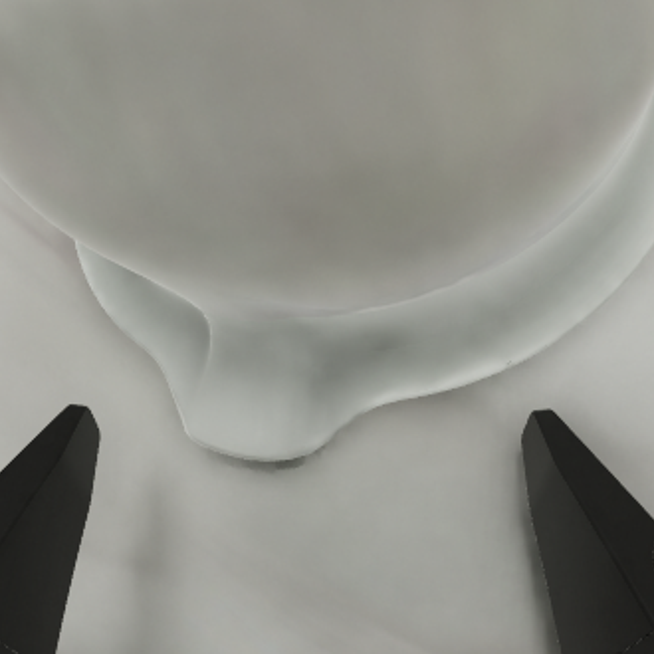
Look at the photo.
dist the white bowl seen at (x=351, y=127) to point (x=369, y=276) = 3.2 centimeters
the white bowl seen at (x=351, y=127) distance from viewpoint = 5.5 centimeters
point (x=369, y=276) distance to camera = 8.4 centimeters
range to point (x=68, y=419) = 10.1 centimeters
